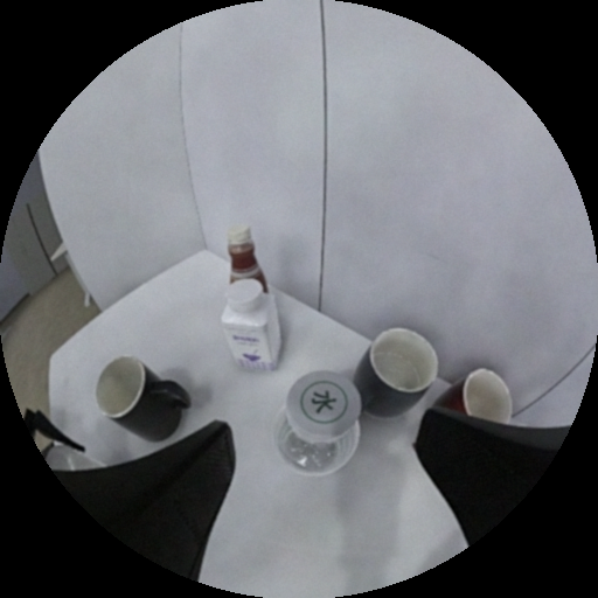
the surface at (131, 350) depth estimate: 11 in
viewer distance to the dark grey mug at pixel (394, 360): 9 in
depth reading for the surface at (106, 270): 15 in
